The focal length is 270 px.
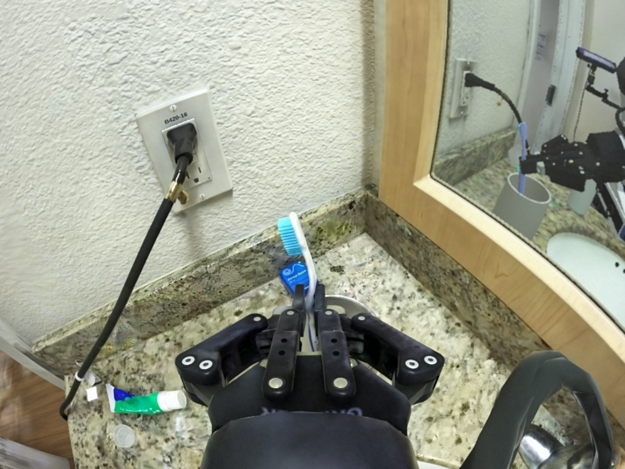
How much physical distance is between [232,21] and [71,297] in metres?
0.347

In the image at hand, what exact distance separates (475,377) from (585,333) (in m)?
0.140

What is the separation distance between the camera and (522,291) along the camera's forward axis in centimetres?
20.1

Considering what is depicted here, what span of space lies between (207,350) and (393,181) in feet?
0.908

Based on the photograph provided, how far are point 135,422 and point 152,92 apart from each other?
36.0 centimetres

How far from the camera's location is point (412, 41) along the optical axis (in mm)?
196

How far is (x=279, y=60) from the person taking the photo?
0.739 ft

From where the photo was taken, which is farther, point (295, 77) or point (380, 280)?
point (380, 280)

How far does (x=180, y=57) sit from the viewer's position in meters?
0.178

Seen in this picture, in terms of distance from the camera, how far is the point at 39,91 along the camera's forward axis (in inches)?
4.69

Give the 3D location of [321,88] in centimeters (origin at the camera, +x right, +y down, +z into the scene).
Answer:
(1.0, -15.8, 26.6)

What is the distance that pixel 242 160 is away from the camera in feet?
0.889

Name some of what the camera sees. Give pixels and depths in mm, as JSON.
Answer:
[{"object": "green tube", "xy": [121, 405], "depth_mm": 228}]

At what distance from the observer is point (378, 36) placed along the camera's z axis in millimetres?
250

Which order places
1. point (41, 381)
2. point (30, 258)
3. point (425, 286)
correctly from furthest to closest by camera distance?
point (41, 381) → point (425, 286) → point (30, 258)

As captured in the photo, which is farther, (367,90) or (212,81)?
(367,90)

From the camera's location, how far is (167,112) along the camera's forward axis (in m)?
0.196

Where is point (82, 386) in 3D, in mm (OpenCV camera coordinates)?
(-330, 218, 248)
